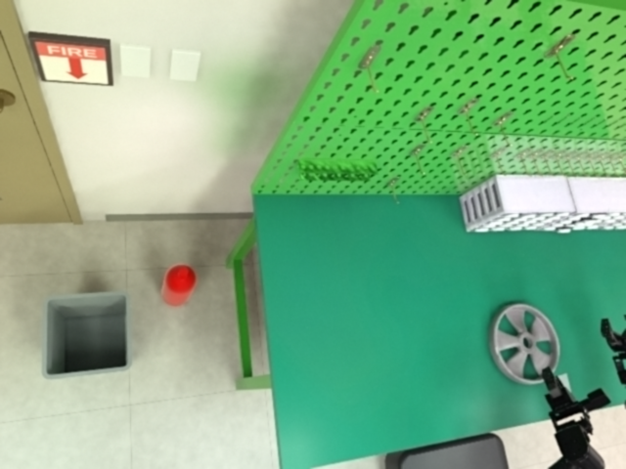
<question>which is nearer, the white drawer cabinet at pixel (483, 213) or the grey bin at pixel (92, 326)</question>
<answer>the white drawer cabinet</answer>
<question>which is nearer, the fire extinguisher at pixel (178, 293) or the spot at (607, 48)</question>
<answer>the spot at (607, 48)</answer>
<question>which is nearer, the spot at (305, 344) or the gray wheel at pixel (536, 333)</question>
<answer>the spot at (305, 344)</answer>
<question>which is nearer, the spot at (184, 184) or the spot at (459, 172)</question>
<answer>the spot at (459, 172)</answer>
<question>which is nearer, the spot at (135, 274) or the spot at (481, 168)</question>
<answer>the spot at (481, 168)</answer>
